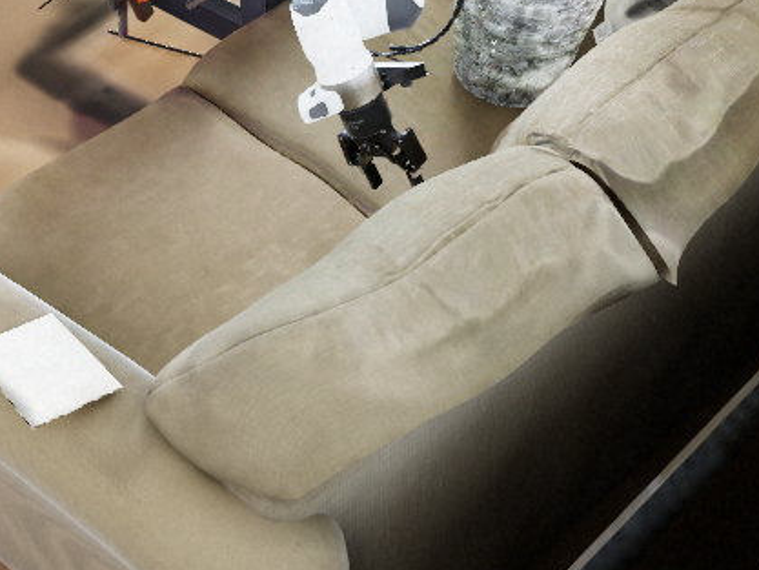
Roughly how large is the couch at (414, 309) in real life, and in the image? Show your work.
Real size ≈ 66.1 cm
Opposite edges: (183, 456), (603, 191)
Size in pixels = √((603 - 183)² + (456 - 191)²) = 497 px
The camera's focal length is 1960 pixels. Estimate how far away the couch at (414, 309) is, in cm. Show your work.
Distance from the camera = focal length × real size / size in pixels = 1960 × 66.1 / 497 = 260.7 cm
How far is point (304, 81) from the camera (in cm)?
332.4
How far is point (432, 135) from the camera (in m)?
3.24
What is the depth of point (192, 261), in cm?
302.3
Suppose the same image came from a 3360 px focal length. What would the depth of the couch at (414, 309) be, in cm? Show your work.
Distance from the camera = focal length × real size / size in pixels = 3360 × 66.1 / 497 = 446.9 cm
